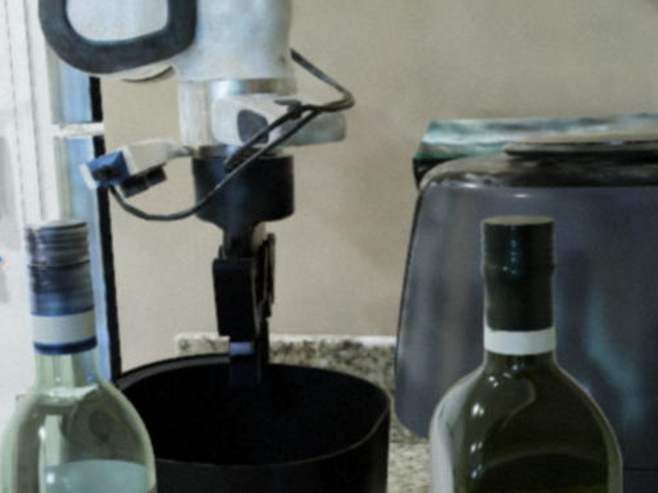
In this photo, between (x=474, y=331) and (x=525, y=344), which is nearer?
(x=525, y=344)

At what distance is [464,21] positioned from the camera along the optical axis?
103.6 cm

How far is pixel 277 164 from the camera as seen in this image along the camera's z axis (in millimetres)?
792

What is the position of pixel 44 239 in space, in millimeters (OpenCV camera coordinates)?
(-130, -3, 501)

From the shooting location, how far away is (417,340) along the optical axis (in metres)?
0.609

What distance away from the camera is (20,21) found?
2.168 m

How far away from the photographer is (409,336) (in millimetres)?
620

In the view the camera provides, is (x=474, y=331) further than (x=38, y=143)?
No

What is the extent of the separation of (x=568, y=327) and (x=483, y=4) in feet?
1.807

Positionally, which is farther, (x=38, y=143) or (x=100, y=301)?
(x=38, y=143)

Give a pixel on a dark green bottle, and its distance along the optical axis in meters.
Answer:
[514, 429], 0.442 meters

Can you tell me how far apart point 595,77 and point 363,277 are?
30.0cm

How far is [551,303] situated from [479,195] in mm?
132

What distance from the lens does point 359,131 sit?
107.9cm

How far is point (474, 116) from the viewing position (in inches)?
41.25

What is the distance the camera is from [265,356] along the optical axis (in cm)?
86.7

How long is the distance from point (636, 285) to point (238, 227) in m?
0.332

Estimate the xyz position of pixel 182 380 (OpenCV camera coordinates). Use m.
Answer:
(-0.111, 0.102, 0.828)
